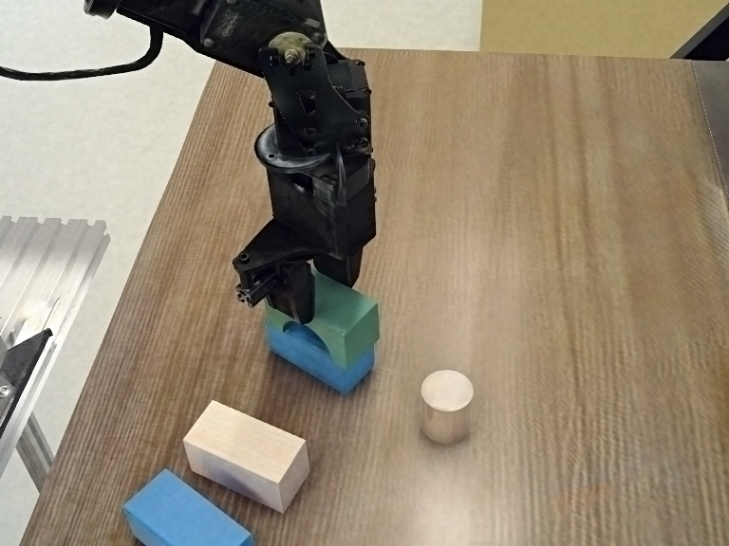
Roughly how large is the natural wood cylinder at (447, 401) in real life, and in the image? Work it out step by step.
Real size ~ 4.1 cm
Opposite edges: (447, 369), (447, 443)
Size in pixels = 443 - 369 = 74 px
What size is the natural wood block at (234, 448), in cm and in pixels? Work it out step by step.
Real size ~ 6.6 cm
Opposite edges: (191, 428), (303, 481)
Size in pixels = sqrt((303 - 191)**2 + (481 - 428)**2) = 124 px
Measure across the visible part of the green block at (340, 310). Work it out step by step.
Real size ~ 3.4 cm
Opposite edges: (324, 342), (352, 289)
Size in pixels = sqrt((352 - 324)**2 + (342 - 289)**2) = 60 px
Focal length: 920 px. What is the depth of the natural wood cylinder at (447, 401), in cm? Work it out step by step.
Distance from the camera = focal length * real size / size in pixels = 920 * 4.1 / 74 = 51.0 cm
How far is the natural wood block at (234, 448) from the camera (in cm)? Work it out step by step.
Distance from the camera = focal length * real size / size in pixels = 920 * 6.6 / 124 = 49.0 cm
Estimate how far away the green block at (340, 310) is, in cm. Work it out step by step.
Distance from the camera = focal length * real size / size in pixels = 920 * 3.4 / 60 = 52.1 cm
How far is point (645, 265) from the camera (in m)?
0.609
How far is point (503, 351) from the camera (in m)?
0.562
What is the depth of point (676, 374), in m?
0.544
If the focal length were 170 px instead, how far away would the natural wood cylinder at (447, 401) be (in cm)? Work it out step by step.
Distance from the camera = focal length * real size / size in pixels = 170 * 4.1 / 74 = 9.4 cm
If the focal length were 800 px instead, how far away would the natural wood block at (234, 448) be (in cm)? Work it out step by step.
Distance from the camera = focal length * real size / size in pixels = 800 * 6.6 / 124 = 42.6 cm
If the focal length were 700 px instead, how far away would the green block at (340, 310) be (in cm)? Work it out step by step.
Distance from the camera = focal length * real size / size in pixels = 700 * 3.4 / 60 = 39.7 cm
